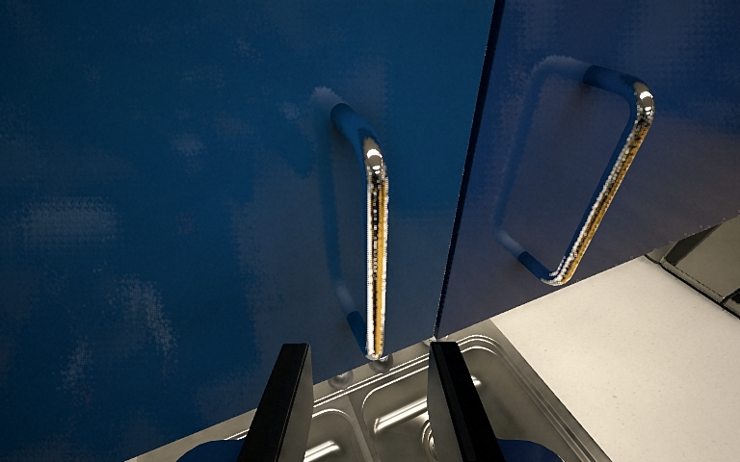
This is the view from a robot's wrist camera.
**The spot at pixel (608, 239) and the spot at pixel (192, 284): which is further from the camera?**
the spot at pixel (608, 239)

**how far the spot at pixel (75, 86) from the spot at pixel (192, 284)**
68 millimetres

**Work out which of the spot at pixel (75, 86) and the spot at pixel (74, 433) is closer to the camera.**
the spot at pixel (75, 86)

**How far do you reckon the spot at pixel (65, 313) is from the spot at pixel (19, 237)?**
31 millimetres

